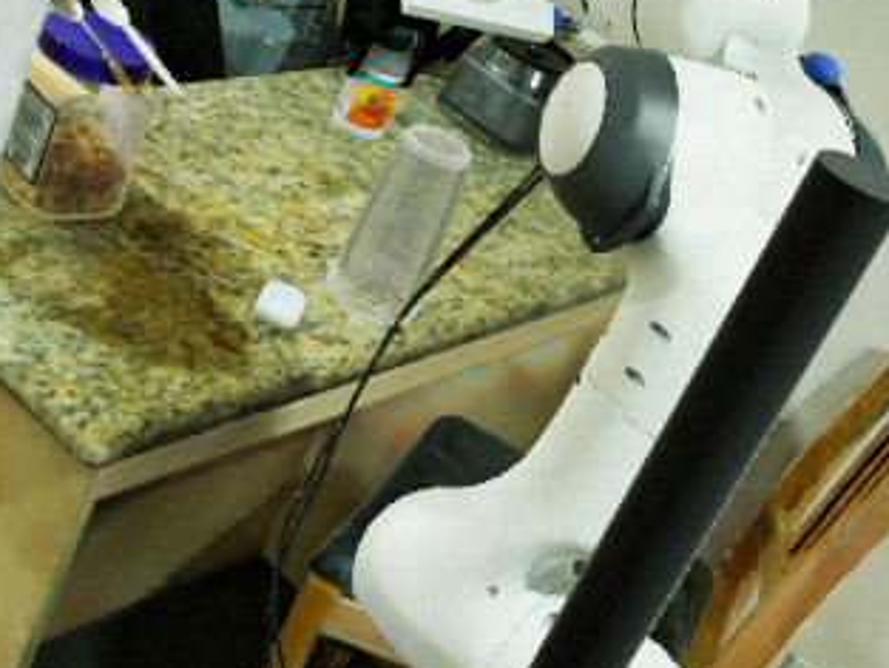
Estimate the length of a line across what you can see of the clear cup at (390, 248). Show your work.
Physical size ≈ 20.2 cm
Endpoints: (353, 312), (455, 136)
Size in pixels = sqrt((455 - 353)^2 + (312 - 136)^2) = 203 px
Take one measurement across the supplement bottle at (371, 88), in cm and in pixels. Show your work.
Physical size ≈ 9.0 cm
Endpoints: (352, 136), (387, 48)
Size in pixels = sqrt((387 - 352)^2 + (136 - 48)^2) = 95 px
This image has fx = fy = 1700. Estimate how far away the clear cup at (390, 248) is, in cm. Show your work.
Depth = focal length * physical size / size in pixels = 1700 * 20.2 / 203 = 169.2 cm
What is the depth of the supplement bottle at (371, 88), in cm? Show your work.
Depth = focal length * physical size / size in pixels = 1700 * 9.0 / 95 = 161.1 cm
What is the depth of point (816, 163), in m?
0.439
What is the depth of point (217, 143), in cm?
194.0
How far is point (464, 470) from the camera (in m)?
2.177
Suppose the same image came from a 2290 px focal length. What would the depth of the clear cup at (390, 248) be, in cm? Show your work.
Depth = focal length * physical size / size in pixels = 2290 * 20.2 / 203 = 227.9 cm
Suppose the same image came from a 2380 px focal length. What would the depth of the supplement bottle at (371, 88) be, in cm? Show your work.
Depth = focal length * physical size / size in pixels = 2380 * 9.0 / 95 = 225.5 cm
